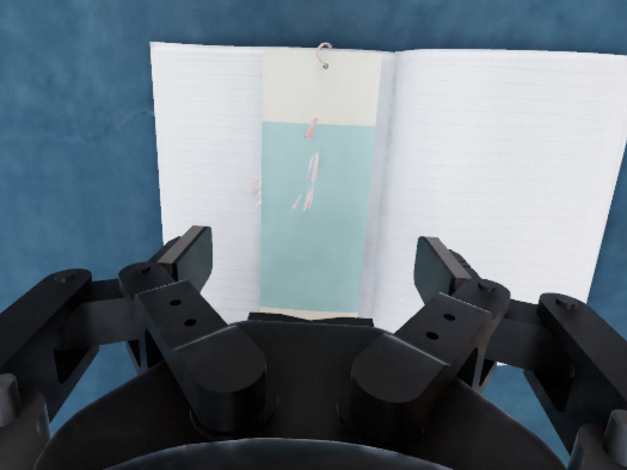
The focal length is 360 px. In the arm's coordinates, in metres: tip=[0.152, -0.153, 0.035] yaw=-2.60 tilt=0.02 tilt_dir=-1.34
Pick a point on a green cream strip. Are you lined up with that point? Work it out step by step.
Green cream strip: pixel (315, 204)
Where the gripper would land: (314, 200)
Error right in the picture ≈ 0.001 m
Error up in the picture ≈ -0.003 m
Picture right, in the arm's axes = (cos(yaw), sin(yaw)) = (cos(-2.60), sin(-2.60)) = (-0.857, -0.516)
Picture up, in the arm's axes = (-sin(yaw), cos(yaw)) = (0.516, -0.857)
Move = error right × picture right + error up × picture up = 0.001 × (-0.857, -0.516) + (-0.003) × (0.516, -0.857) = (-0.002, 0.002) m
Goal = tip + move = (0.152, -0.153) + (-0.002, 0.002) = (0.150, -0.151) m
Distance to move = √((-0.002)² + 0.002²) = 0.003 m
Lined up (within 0.02 m)? 0.003 < 0.02, so yes
